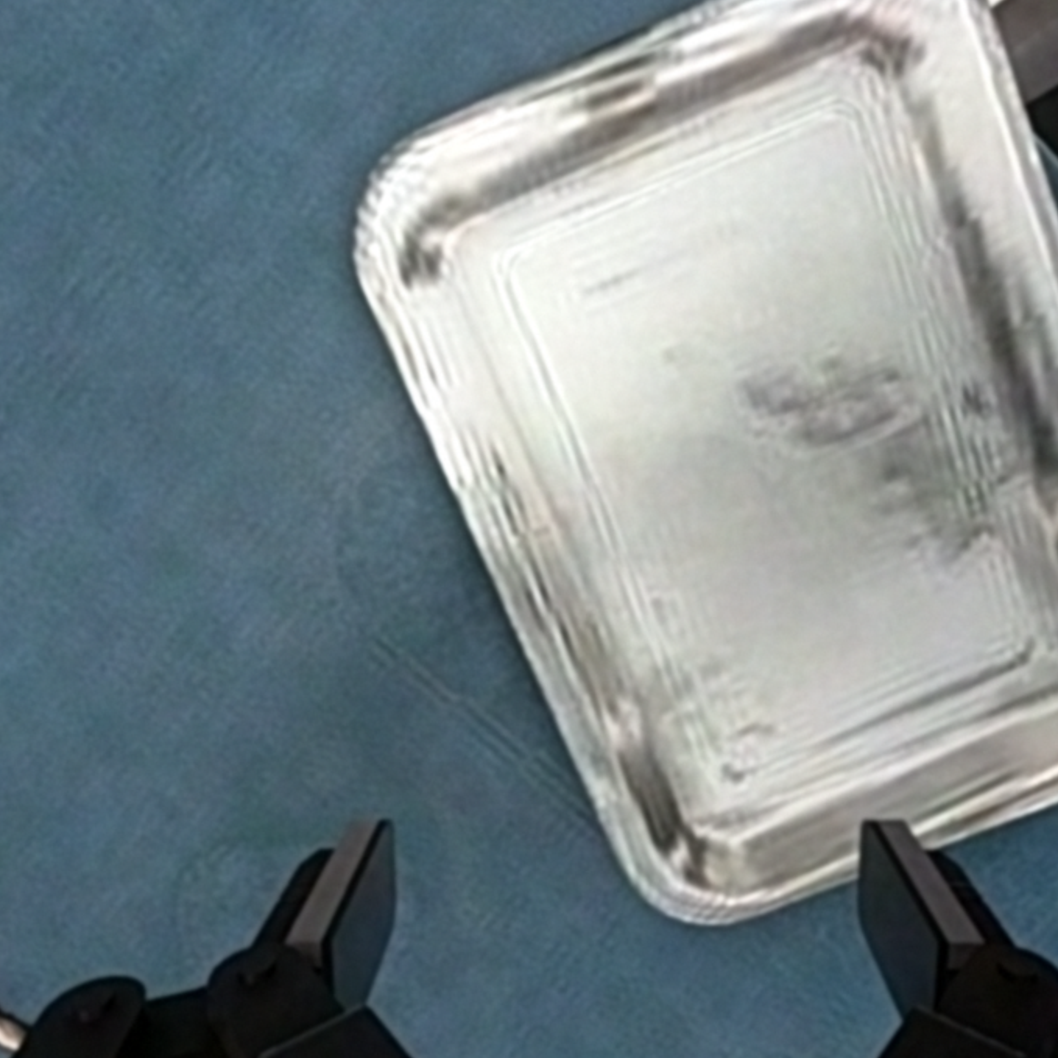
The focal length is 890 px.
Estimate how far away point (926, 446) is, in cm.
28.1
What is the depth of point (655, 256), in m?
0.272
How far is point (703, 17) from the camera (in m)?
0.245
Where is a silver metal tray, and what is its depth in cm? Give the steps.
Position in the image: (714, 382)
Edge pixels: (626, 33), (980, 830)
Apparent size = sqrt((980 - 626)^2 + (830 - 33)^2) = 872 px
Actual size ≈ 26.2 cm
Depth = focal length * actual size / apparent size = 890 * 26.2 / 872 = 26.7 cm
